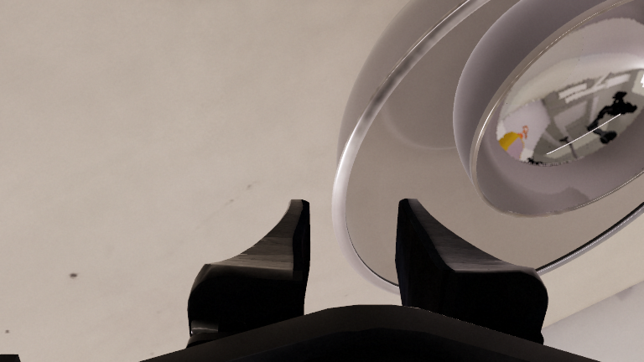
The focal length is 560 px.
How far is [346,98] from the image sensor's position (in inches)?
12.05

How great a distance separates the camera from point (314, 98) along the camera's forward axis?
11.78 inches

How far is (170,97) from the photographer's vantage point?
272 millimetres

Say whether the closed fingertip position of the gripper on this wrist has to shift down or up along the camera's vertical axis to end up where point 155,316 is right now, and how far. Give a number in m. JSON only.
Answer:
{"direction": "down", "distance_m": 0.077}

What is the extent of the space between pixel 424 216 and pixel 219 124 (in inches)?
6.15

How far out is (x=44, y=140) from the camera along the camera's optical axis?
268mm

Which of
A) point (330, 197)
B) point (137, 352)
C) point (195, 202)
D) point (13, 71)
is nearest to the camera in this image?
point (13, 71)

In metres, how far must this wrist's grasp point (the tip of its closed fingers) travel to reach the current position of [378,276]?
0.107

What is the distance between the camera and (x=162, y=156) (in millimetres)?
295

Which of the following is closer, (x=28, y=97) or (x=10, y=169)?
(x=28, y=97)

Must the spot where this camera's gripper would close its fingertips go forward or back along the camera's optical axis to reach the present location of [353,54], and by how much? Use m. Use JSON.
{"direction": "forward", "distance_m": 0.096}

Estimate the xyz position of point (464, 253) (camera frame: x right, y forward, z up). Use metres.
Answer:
(0.036, 0.141, -0.018)

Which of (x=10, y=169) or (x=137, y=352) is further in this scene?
(x=137, y=352)

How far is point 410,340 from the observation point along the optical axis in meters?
0.097

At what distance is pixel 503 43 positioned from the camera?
9.59 inches

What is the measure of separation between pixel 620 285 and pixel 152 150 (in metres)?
0.518

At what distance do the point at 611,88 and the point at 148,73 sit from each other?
25.4 centimetres

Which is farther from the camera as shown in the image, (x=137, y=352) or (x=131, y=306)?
(x=137, y=352)

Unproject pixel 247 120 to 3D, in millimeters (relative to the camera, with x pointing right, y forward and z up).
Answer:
(-39, 296, 32)

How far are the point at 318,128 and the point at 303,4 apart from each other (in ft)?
0.250

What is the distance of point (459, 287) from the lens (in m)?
0.120

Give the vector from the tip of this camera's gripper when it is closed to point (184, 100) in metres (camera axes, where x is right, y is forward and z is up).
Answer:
(-0.079, 0.085, 0.057)

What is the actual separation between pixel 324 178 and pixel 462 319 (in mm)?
225

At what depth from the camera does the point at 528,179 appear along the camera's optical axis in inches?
12.84

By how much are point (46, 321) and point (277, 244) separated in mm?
275

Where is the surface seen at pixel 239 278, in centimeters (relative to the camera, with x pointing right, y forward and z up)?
(-1.7, 11.8, -2.1)

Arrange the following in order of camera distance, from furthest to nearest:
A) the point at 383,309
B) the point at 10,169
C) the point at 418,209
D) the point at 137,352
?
the point at 137,352, the point at 10,169, the point at 418,209, the point at 383,309
